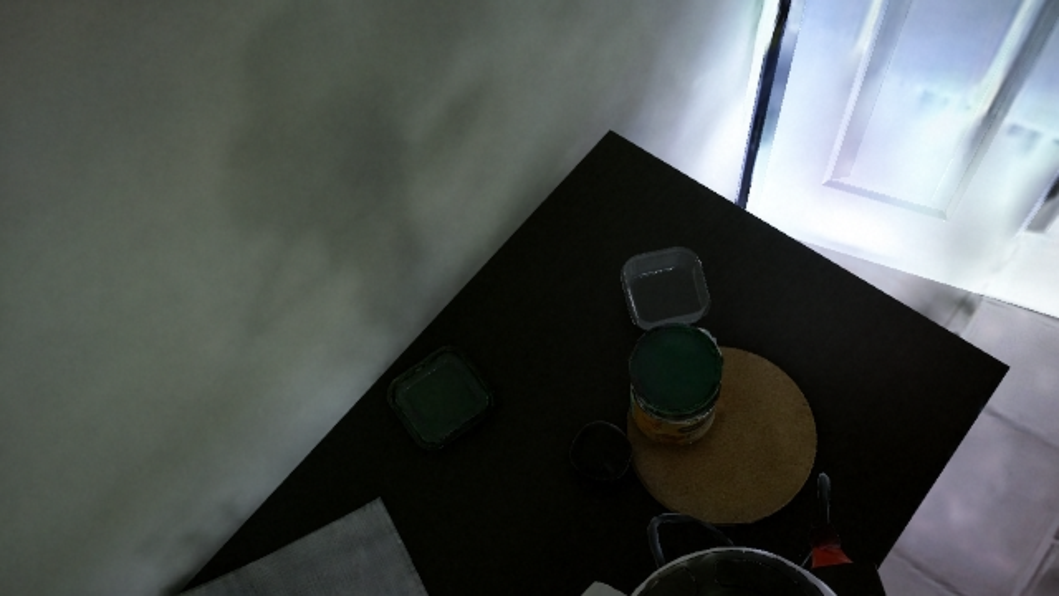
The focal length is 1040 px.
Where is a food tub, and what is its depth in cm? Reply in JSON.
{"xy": [670, 436], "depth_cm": 98.6}
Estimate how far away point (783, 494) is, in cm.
97.9
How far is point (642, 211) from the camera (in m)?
1.151
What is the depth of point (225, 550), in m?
0.999
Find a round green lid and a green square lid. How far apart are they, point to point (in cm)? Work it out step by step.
Round green lid: pixel (689, 376), depth ≈ 96.9 cm
Green square lid: pixel (429, 396), depth ≈ 105.6 cm
Difference in the image plane ≈ 25.3 cm
Depth difference = 105.6 - 96.9 = 8.7 cm
Total distance = sqrt(difference in the image plane^2 + depth difference^2) = sqrt(25.3^2 + 8.7^2) = 26.8 cm
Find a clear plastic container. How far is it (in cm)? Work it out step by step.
Location: (662, 277)
Edge pixels: (625, 297), (704, 279)
Apparent span = sqrt((704 - 625)^2 + (297 - 279)^2) = 81 px
Physical span ≈ 8.8 cm
Distance = focal length * physical span / apparent span = 1040 * 8.8 / 81 = 113.0 cm
